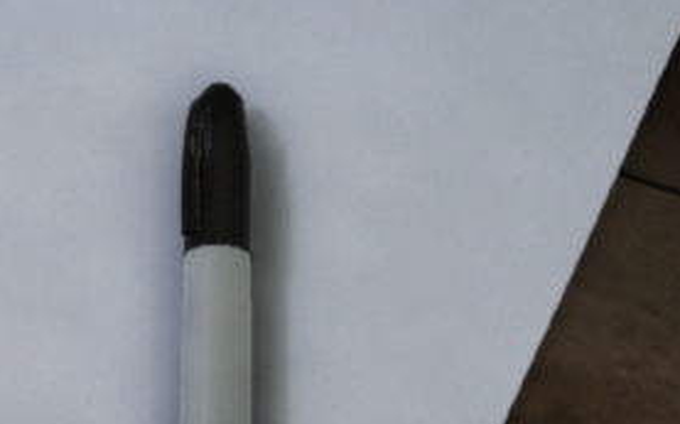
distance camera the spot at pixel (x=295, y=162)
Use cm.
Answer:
Around 23 centimetres
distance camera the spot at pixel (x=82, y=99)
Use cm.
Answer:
Around 23 centimetres
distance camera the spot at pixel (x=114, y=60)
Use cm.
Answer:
Around 24 centimetres
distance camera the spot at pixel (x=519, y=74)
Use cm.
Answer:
Around 25 centimetres
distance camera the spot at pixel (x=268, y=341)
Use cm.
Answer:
Around 21 centimetres
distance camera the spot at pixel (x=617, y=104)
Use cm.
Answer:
Around 25 centimetres
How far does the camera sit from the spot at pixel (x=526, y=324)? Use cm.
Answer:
Around 22 centimetres
